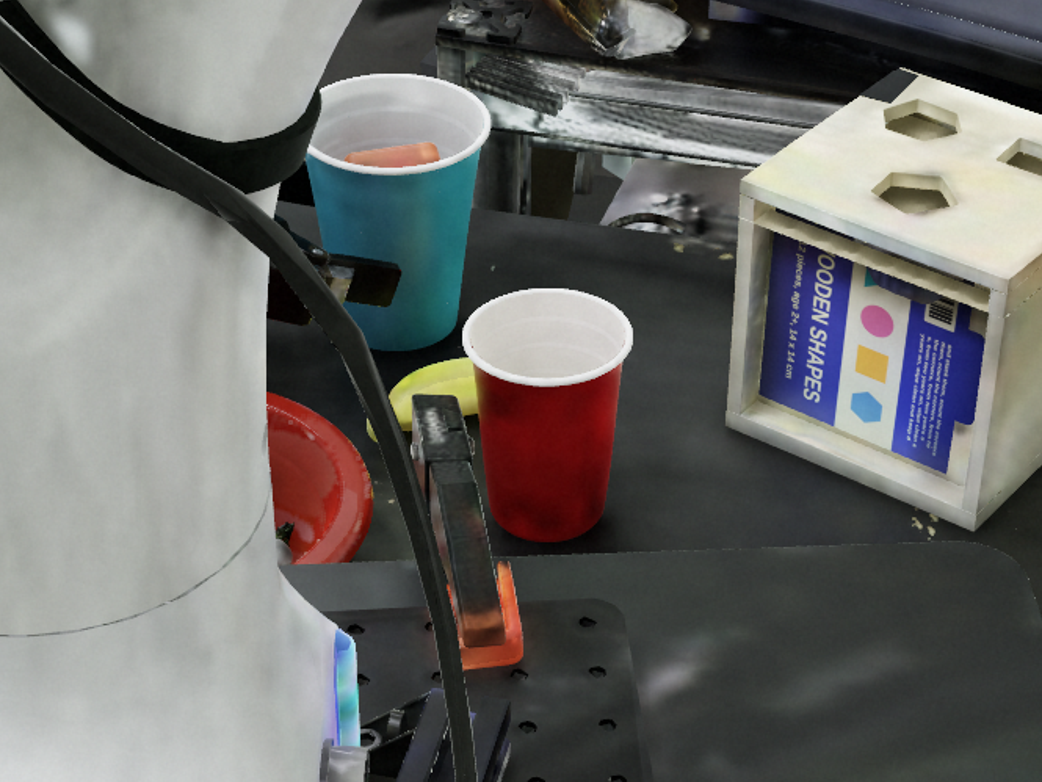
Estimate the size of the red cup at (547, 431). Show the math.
True span ≈ 11.5 cm
Opposite edges: (547, 288), (547, 541)
Apparent span = 541 − 288 = 253 px
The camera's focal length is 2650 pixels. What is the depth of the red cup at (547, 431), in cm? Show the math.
Depth = focal length × true span ÷ apparent span = 2650 × 11.5 ÷ 253 = 120.5 cm
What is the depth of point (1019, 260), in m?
1.152
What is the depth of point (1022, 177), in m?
1.211
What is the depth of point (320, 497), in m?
1.178
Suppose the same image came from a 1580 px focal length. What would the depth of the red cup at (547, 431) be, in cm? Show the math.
Depth = focal length × true span ÷ apparent span = 1580 × 11.5 ÷ 253 = 71.8 cm
